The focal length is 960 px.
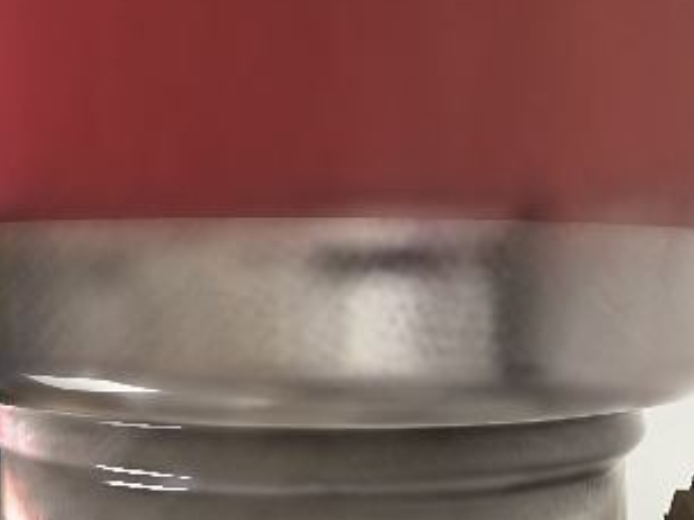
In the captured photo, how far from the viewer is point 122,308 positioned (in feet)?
0.205

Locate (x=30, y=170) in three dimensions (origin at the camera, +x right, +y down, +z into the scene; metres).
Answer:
(-0.022, -0.006, 0.065)

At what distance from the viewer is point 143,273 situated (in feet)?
0.204

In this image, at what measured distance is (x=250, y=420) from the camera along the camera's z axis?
66 mm

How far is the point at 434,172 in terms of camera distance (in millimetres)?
62

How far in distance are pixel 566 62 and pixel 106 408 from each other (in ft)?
0.129

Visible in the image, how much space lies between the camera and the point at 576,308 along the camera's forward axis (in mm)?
66

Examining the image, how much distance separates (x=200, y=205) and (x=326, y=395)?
1.5 cm

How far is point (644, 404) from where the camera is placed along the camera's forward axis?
0.074m

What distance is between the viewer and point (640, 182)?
6.8 centimetres

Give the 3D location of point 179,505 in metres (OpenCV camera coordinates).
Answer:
(-0.013, 0.019, 0.074)

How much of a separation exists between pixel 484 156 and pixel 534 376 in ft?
0.049

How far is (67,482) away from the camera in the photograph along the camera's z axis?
0.258 ft

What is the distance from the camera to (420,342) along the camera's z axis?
0.062m

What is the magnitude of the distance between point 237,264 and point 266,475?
0.018m

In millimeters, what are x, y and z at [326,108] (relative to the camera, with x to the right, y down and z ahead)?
(-1, -10, 62)
